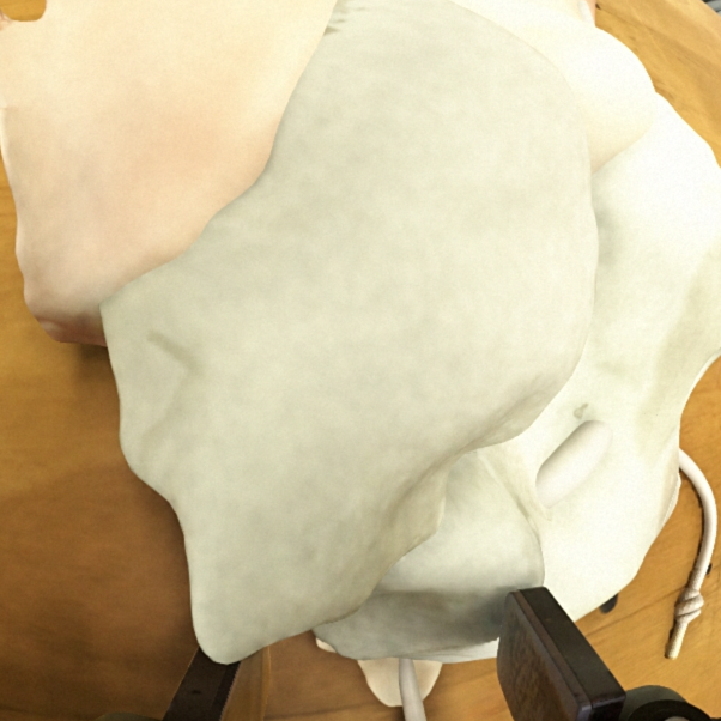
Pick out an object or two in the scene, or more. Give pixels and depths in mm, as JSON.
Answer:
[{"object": "white cloth", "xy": [470, 335], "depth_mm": 48}]

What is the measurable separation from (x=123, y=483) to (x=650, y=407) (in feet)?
0.450

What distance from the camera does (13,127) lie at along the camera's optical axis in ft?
0.140

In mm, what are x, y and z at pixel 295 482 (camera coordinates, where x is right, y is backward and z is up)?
(-6, -39, -11)

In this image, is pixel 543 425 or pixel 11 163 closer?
pixel 11 163

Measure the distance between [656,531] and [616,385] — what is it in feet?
0.206

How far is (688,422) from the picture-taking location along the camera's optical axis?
0.153 metres

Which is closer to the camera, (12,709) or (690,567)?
(12,709)

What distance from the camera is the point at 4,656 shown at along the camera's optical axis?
79 millimetres

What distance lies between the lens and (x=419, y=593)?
81 millimetres

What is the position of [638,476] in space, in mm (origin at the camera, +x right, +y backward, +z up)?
(83, -118, -34)

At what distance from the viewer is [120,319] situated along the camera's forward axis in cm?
5.4

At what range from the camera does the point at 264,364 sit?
4.2cm

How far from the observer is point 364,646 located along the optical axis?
0.092 m

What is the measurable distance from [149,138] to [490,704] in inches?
6.58

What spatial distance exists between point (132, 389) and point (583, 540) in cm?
11.7

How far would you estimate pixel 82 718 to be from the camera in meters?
0.082
